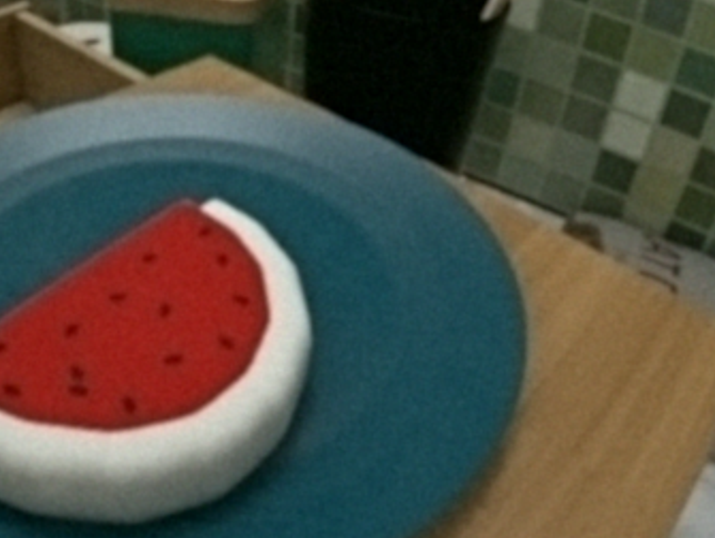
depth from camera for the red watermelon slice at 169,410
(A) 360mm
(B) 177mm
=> (B)
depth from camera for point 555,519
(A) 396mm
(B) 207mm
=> (B)
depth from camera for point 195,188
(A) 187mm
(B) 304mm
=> (B)
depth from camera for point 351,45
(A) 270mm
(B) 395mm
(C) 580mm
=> (B)
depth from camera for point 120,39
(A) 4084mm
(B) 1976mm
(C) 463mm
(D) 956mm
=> (C)
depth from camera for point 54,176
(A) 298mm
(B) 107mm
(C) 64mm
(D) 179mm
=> (A)
